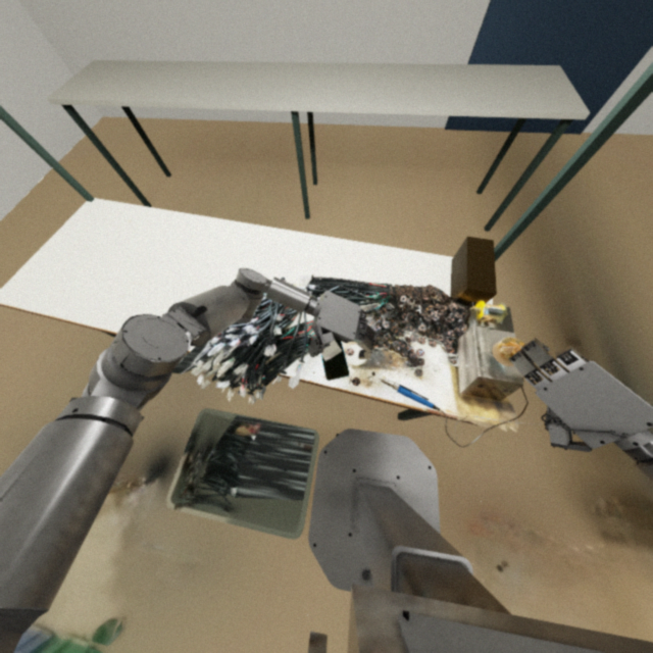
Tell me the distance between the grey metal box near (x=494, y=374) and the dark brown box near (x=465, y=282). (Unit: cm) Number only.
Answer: 29
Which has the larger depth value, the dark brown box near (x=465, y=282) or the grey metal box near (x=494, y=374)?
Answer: dark brown box
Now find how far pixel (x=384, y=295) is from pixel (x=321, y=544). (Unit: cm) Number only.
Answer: 100
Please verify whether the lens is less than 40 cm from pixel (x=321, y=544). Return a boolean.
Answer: false
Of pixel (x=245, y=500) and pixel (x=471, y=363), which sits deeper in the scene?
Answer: pixel (x=245, y=500)
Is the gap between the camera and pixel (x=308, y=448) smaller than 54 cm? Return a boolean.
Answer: false
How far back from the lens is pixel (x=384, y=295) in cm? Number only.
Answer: 85
